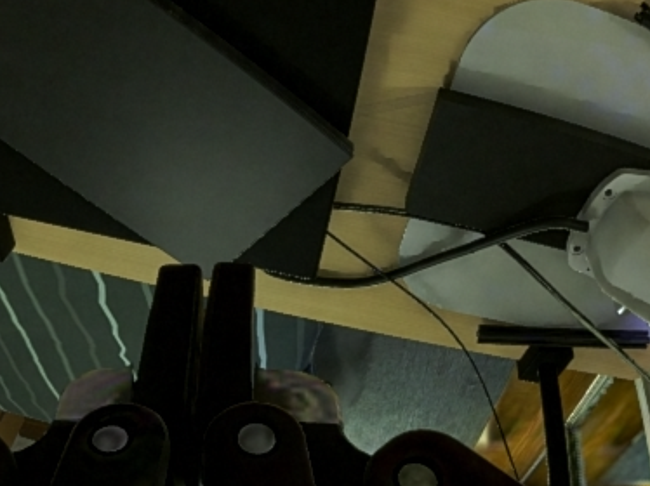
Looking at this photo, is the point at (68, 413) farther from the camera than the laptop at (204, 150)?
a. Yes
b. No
b.
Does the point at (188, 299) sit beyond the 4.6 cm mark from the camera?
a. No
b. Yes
b.
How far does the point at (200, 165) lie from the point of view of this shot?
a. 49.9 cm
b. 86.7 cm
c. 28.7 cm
a.
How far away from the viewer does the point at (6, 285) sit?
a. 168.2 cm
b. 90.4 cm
a.
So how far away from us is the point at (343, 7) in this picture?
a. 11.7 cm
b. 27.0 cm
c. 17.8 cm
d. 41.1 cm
d.
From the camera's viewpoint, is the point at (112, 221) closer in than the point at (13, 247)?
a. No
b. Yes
b.
